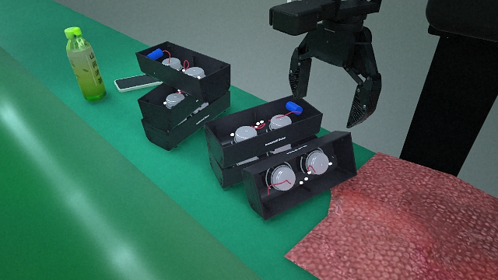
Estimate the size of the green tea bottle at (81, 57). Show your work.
Actual span ≈ 20.5 cm
Endpoints: (70, 27), (98, 101)
Span in the image = √((98 - 70)² + (101 - 27)²) = 79 px
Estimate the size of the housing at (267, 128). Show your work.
Actual span ≈ 23.7 cm
Endpoints: (208, 147), (321, 112)
Span in the image = √((321 - 208)² + (147 - 112)²) = 118 px
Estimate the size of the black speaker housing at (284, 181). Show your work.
Actual span ≈ 23.2 cm
Endpoints: (247, 197), (354, 153)
Span in the image = √((354 - 247)² + (197 - 153)²) = 116 px
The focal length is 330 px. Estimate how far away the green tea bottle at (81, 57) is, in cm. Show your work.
Distance = focal length · actual span / span in the image = 330 · 20.5 / 79 = 85.6 cm
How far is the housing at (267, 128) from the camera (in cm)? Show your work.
Distance = focal length · actual span / span in the image = 330 · 23.7 / 118 = 66.3 cm
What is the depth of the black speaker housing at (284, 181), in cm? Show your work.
Distance = focal length · actual span / span in the image = 330 · 23.2 / 116 = 66.0 cm
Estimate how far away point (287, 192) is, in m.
0.655
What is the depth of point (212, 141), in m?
0.631
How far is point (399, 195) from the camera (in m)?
0.617
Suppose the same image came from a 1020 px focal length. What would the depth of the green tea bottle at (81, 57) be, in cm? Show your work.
Distance = focal length · actual span / span in the image = 1020 · 20.5 / 79 = 264.7 cm
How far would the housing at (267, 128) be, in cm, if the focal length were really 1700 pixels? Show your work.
Distance = focal length · actual span / span in the image = 1700 · 23.7 / 118 = 341.4 cm
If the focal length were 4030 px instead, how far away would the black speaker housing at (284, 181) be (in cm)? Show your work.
Distance = focal length · actual span / span in the image = 4030 · 23.2 / 116 = 806.0 cm
